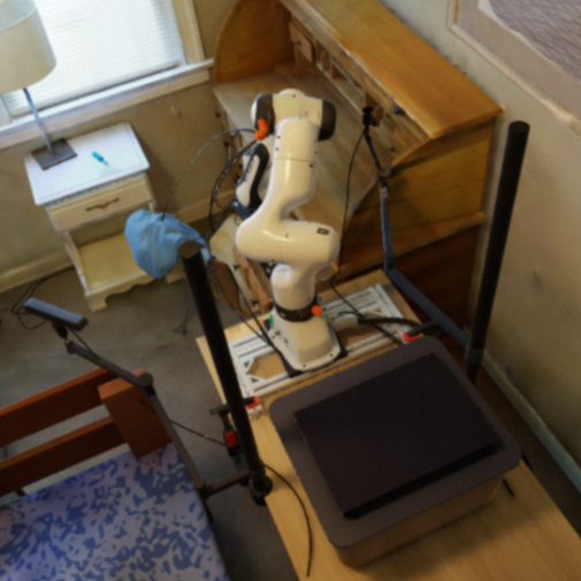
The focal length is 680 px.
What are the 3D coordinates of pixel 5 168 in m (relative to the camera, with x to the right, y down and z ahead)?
(-1.222, -0.522, 2.934)

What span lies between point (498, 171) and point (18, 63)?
1716 millimetres

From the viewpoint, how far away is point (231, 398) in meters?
1.33

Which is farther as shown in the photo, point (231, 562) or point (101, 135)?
point (101, 135)

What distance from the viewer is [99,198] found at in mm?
2798

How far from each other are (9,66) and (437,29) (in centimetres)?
149.6

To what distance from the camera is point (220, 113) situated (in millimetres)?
3014

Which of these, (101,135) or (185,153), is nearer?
(101,135)

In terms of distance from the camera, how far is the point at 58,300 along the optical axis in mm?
3276

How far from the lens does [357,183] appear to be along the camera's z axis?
247.0 cm

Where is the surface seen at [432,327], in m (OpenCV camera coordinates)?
(0.385, 0.101, 1.856)

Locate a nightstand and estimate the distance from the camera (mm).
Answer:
(91,206), 2807 mm

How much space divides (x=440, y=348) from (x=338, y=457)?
38.7 centimetres

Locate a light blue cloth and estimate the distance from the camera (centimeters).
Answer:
(162,246), 231.2 centimeters

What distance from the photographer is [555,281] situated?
2111 millimetres

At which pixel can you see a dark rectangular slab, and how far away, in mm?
(402, 418), 1481 mm

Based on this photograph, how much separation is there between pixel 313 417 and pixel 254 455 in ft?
0.52

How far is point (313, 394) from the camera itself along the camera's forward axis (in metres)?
1.58

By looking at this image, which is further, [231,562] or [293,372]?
[231,562]

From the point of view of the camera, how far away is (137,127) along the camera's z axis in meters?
3.05
